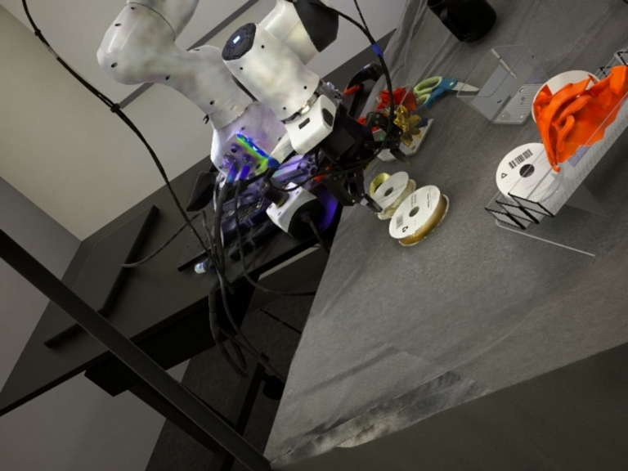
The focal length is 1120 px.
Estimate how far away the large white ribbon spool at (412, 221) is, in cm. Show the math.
Real size: about 9.4 cm
Edges: (397, 239), (440, 192)
Size in pixels = sqrt((440 - 397)^2 + (239 - 192)^2) = 64 px
Depth = focal length * real size / size in pixels = 1120 * 9.4 / 64 = 164.5 cm
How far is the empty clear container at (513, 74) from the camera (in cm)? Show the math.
Real size: about 12.6 cm
Edges: (484, 116), (532, 50)
Size in pixels = sqrt((532 - 484)^2 + (116 - 50)^2) = 82 px
Depth = focal length * real size / size in pixels = 1120 * 12.6 / 82 = 172.1 cm
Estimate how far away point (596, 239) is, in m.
1.338
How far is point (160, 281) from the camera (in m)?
2.377
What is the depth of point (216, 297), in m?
2.128
